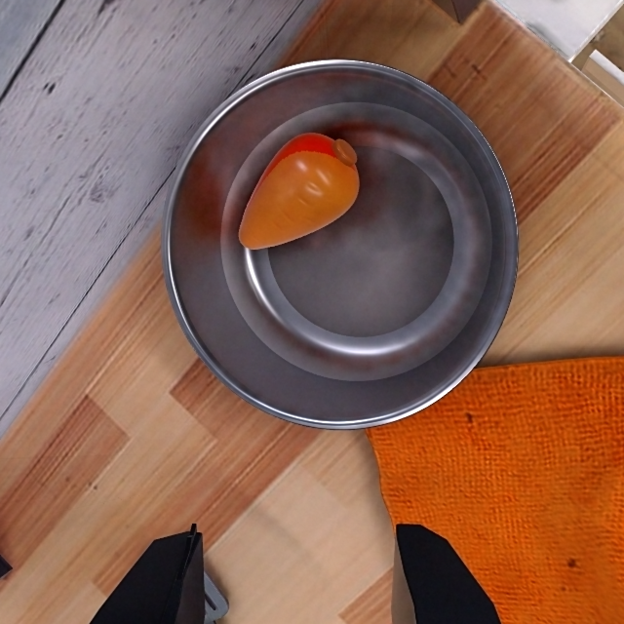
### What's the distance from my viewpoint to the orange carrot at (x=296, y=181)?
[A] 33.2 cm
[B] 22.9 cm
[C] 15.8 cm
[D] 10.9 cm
[B]

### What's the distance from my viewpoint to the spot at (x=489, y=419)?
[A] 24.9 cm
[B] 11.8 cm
[A]

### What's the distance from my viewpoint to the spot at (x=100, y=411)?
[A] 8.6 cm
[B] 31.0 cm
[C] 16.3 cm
[B]

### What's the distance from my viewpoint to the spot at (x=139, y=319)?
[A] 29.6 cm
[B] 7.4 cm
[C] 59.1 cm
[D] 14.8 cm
[A]

